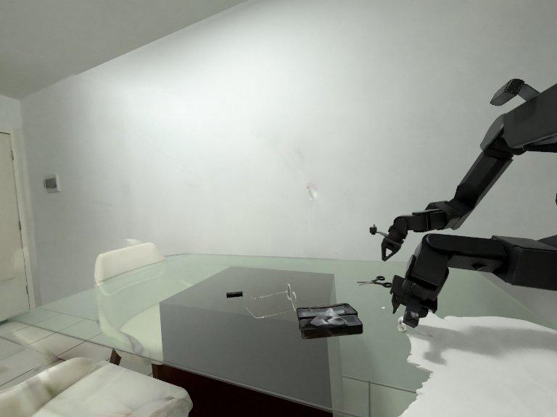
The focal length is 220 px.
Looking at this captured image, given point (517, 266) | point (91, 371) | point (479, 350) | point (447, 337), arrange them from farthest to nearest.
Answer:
point (91, 371) → point (447, 337) → point (479, 350) → point (517, 266)

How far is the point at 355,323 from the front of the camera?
2.145 ft

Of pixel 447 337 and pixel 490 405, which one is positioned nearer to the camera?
pixel 490 405

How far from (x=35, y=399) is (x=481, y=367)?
1378mm

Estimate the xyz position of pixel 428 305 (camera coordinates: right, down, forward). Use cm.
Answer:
(35.6, 23.0, 53.5)

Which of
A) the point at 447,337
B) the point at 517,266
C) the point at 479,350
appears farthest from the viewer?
the point at 447,337

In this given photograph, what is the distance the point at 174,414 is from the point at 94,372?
19.48 inches

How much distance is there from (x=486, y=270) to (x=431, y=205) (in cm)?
49.2

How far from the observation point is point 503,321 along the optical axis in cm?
61.0

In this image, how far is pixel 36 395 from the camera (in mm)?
814

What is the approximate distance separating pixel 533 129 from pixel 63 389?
178.9 centimetres

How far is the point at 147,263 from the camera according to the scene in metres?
1.590

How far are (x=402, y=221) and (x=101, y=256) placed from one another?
161.6 centimetres

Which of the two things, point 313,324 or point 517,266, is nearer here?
point 517,266

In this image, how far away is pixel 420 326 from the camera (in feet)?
2.021

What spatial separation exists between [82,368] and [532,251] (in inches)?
61.03

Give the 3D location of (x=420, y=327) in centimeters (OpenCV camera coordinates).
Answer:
(38.7, 32.5, 61.3)

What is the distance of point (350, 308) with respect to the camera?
710mm

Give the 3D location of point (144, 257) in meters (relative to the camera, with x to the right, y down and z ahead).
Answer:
(-0.943, 0.345, 1.585)

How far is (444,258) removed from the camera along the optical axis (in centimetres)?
50.8

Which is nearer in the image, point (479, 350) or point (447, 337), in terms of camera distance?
point (479, 350)

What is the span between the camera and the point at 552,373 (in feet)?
1.411

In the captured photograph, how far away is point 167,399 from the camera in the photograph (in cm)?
80.6
